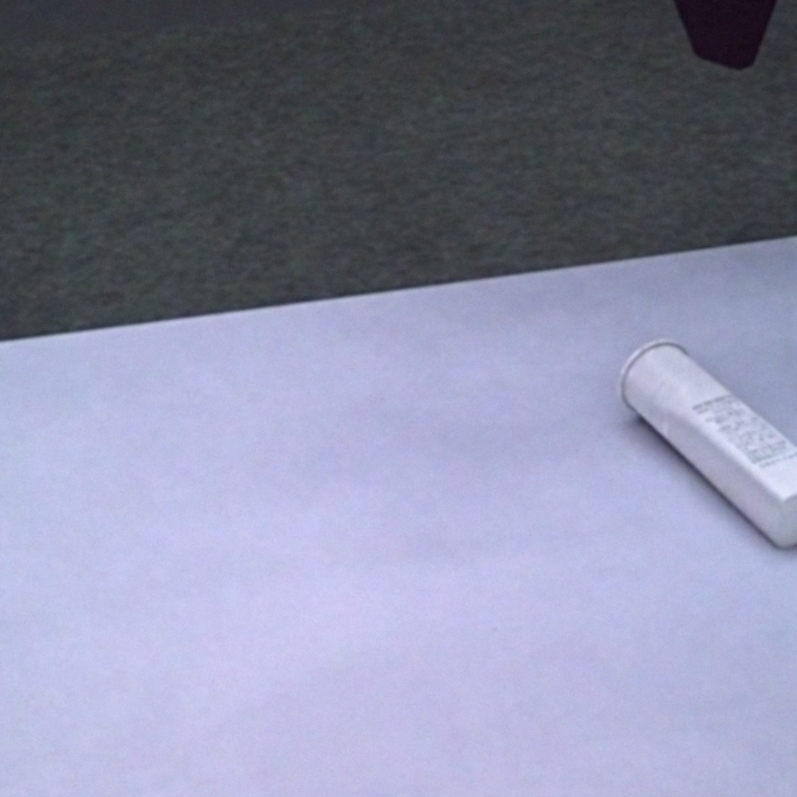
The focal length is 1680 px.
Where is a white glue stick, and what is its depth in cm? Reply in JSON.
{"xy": [707, 421], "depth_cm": 51.7}
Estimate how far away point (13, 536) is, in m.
0.541
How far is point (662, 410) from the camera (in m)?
0.534
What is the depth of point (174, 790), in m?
0.434
